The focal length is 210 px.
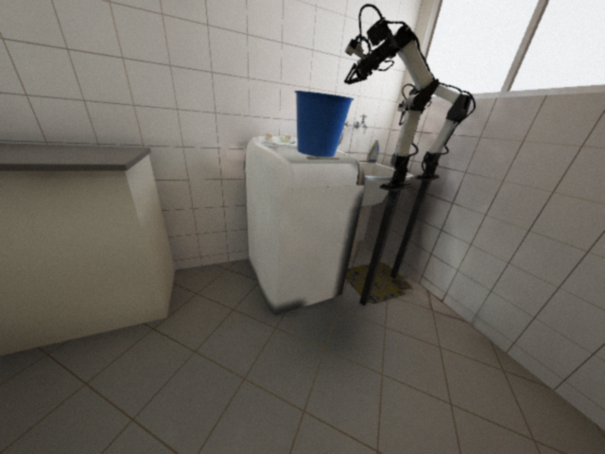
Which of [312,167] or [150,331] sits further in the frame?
[150,331]

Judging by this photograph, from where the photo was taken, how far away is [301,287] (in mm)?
1286

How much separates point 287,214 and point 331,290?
698 millimetres

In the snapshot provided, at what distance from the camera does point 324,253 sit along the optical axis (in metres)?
1.250

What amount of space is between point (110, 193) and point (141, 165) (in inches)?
10.69

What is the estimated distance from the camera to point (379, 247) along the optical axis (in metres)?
1.259

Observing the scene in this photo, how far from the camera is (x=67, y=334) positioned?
1.075 m

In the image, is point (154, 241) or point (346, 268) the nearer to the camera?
point (154, 241)

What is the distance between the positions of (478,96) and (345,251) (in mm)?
1197

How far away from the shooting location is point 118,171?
0.866 m

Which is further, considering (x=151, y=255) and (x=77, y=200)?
(x=151, y=255)

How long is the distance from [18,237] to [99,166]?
1.436 feet

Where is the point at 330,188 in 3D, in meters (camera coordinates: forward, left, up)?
(1.062, -0.140, 0.192)

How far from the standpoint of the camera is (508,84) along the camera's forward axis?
3.656 ft

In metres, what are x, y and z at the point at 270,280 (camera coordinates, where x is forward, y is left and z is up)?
(1.220, 0.183, -0.308)

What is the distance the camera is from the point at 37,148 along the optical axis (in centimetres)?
96.5

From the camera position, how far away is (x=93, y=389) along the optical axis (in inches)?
35.87
